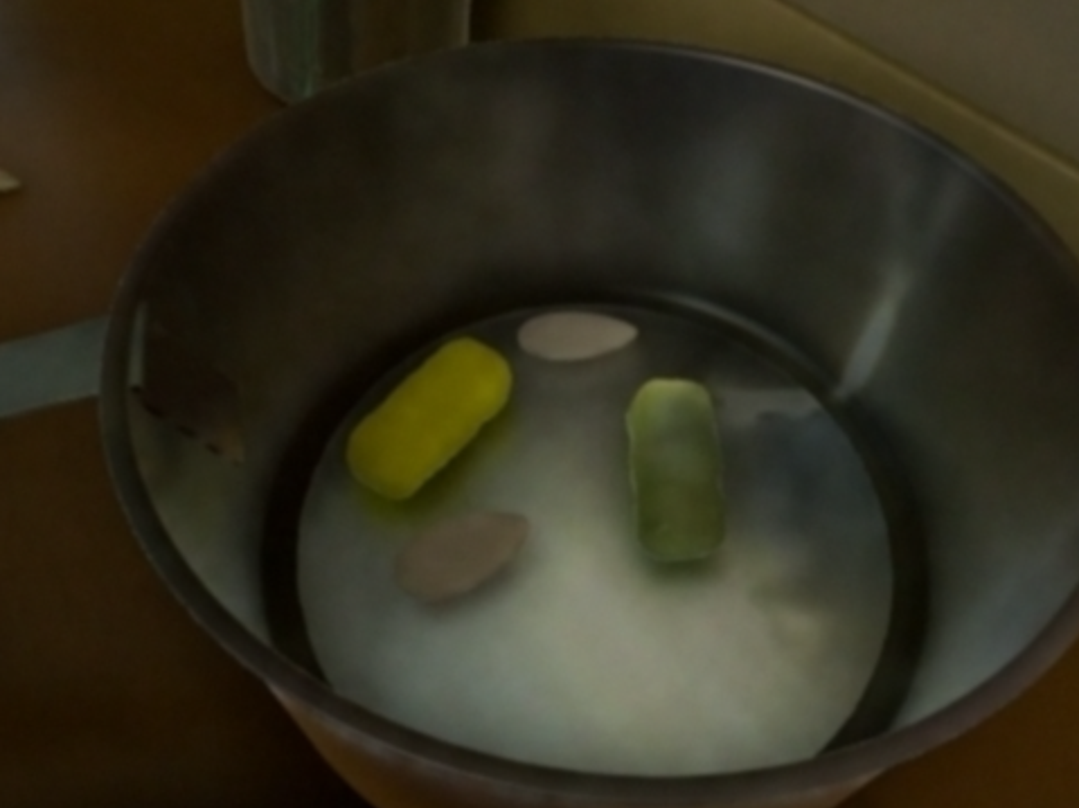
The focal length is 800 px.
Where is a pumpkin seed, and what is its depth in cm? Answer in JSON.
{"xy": [584, 327], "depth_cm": 11.5}
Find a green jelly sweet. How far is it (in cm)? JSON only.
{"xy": [672, 413], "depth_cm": 9.9}
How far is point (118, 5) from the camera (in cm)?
16.9
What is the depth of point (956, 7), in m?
0.11
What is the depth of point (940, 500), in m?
0.09
